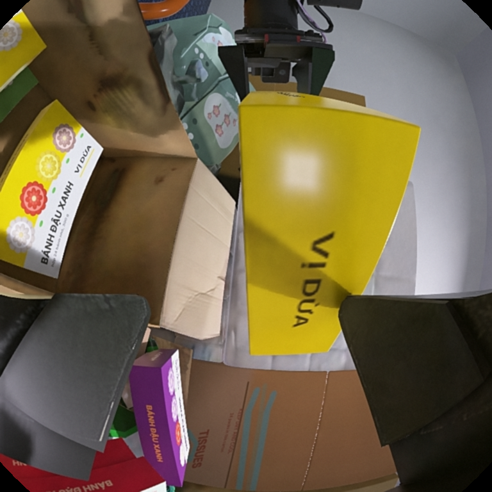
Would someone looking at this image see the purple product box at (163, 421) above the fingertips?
No.
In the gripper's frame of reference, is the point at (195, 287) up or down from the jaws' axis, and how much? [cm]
Down: 16.8 centimetres.
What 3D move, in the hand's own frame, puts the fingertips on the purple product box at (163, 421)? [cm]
Left: 11.7 centimetres, down: 27.5 centimetres, forward: 0.7 centimetres.
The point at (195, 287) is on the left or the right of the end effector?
Left.
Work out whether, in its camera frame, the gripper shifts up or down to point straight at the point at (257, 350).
Down.
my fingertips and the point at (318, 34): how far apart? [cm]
23.6 centimetres.
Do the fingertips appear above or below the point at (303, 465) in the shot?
Above.
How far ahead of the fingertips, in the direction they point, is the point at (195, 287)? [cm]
19.1 centimetres.
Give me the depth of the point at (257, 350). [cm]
12.5 centimetres.
